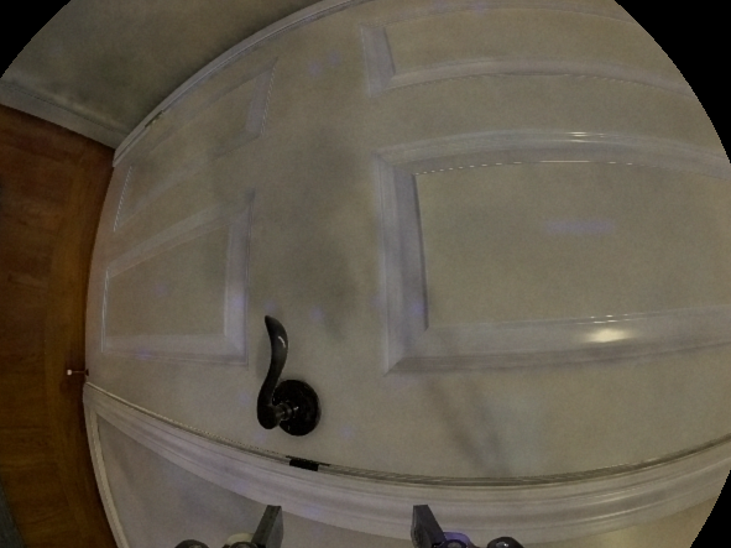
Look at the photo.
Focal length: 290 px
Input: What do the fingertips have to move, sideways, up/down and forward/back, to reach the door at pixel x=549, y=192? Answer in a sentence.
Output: The arm brings its fingertips to the door at pixel x=549, y=192 by translating the gripper 20.1cm to the right, 24.0cm up and 5.3cm forward.
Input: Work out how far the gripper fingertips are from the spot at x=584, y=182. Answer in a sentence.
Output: The straight-line distance between the gripper tips and the spot at x=584, y=182 is 35.0cm.
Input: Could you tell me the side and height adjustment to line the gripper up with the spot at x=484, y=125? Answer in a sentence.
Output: In the plane perpendicular to the gripper's axis, the tool must move to align with the spot at x=484, y=125 by 15.4cm to the right and 33.2cm up.
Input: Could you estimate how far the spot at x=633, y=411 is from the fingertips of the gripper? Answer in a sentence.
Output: The gap between the jaw tips and the spot at x=633, y=411 is about 27.5cm.
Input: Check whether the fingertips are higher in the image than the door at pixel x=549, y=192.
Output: No.
